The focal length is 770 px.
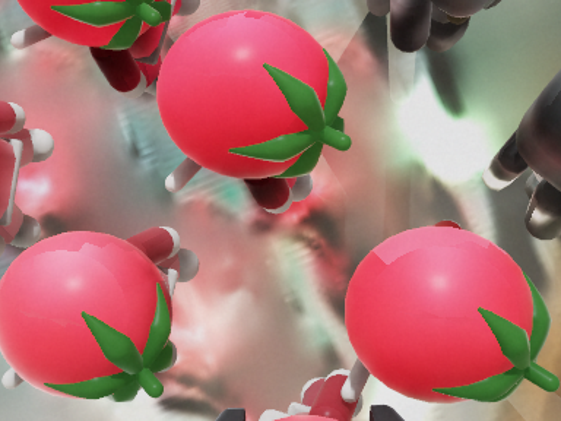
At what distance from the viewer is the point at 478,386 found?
10.3 centimetres

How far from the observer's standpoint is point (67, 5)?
0.386 ft

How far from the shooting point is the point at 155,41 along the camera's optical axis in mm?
147

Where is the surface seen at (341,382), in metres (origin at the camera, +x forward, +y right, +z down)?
(0.125, 0.010, 0.028)

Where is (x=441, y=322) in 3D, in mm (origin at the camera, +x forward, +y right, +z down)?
(101, 21, 15)

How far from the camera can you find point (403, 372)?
105 mm

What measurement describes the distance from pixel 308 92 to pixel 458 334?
39mm

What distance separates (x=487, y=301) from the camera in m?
0.101

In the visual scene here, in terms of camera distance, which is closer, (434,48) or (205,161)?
(205,161)

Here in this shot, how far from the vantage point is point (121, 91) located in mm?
148

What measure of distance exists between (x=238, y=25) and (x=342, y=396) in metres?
0.058

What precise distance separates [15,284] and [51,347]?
0.011 metres

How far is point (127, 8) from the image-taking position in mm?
119

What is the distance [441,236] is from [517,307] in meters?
0.014

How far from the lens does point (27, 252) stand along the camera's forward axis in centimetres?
11.7

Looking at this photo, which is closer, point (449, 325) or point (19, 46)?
point (449, 325)
